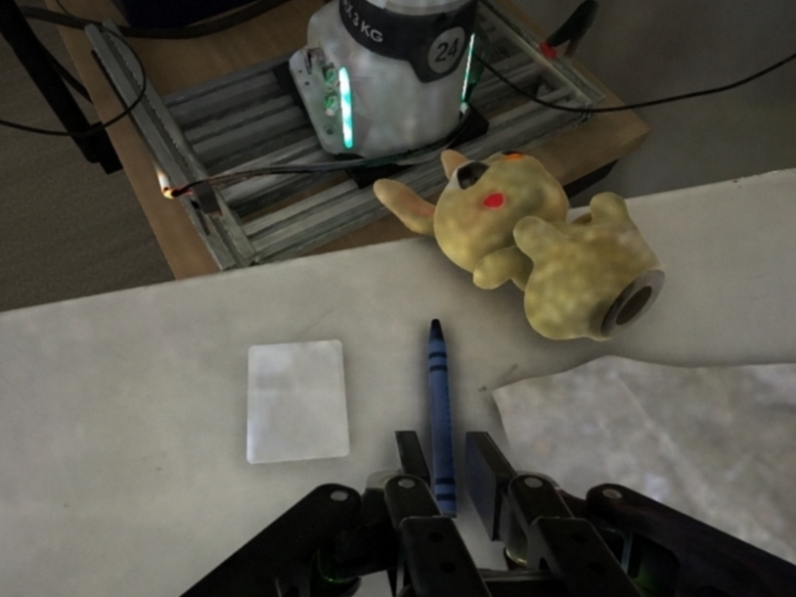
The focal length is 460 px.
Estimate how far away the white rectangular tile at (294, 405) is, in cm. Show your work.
Physical size ≈ 5.0 cm
Edge pixels: (290, 343), (299, 459)
Size in pixels = sqrt((299 - 290)^2 + (459 - 343)^2) = 116 px
Distance = focal length * physical size / size in pixels = 460 * 5.0 / 116 = 19.8 cm
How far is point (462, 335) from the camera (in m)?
0.206
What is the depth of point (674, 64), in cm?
105.0
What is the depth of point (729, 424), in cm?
18.8
